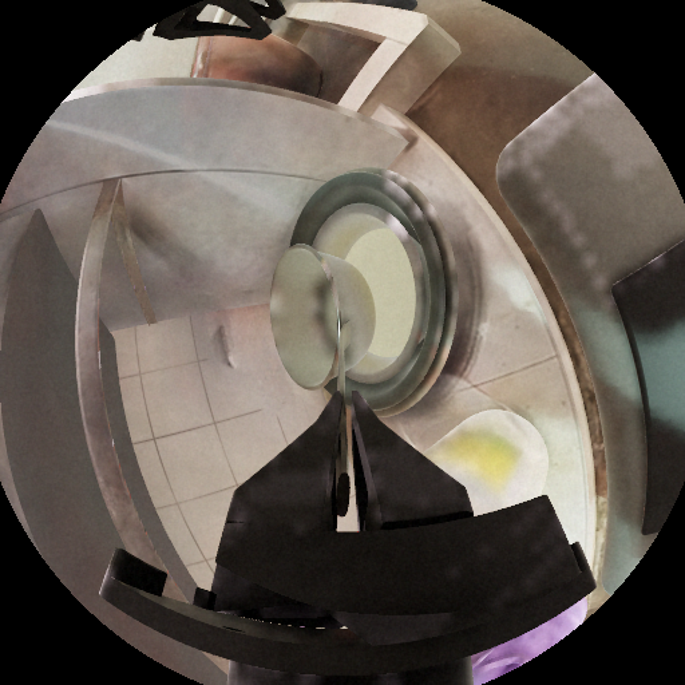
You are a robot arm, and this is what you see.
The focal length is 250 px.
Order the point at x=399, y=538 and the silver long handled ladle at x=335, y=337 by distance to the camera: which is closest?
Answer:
The point at x=399, y=538
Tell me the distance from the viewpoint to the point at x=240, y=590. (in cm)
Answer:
4.9 centimeters
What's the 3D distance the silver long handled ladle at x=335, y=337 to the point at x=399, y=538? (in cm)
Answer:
36.3 centimeters
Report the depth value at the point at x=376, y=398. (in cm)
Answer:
31.5 centimeters
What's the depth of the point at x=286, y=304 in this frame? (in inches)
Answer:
15.5 inches
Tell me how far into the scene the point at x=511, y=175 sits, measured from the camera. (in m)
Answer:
0.128 meters
